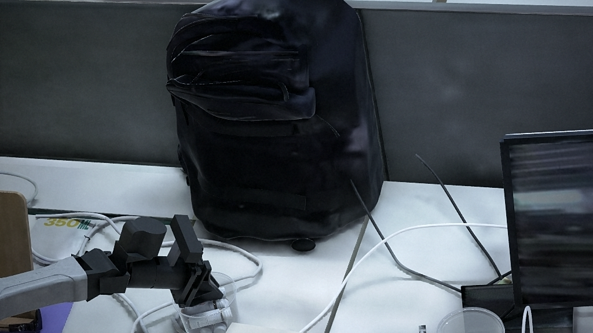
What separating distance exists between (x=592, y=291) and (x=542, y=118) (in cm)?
41.8

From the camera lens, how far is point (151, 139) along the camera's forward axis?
3.120 meters

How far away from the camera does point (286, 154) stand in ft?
9.256

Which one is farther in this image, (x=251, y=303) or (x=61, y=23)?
(x=61, y=23)

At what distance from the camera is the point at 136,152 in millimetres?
3157

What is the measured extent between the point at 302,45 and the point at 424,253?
1.494 feet

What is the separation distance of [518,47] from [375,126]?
329mm

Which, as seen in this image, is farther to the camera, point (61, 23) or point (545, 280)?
point (61, 23)

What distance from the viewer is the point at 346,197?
2.869 m

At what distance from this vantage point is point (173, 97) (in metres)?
2.920

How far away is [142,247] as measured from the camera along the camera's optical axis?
2588mm

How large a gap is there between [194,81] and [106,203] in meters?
0.459

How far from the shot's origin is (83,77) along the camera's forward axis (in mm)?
3054

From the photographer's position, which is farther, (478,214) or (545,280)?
(478,214)

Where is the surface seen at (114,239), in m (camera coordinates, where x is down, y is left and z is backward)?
(0.142, 0.352, -2.987)

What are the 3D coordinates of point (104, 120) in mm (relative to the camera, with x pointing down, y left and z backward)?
(-93, 389, -3120)

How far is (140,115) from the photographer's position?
10.110 ft
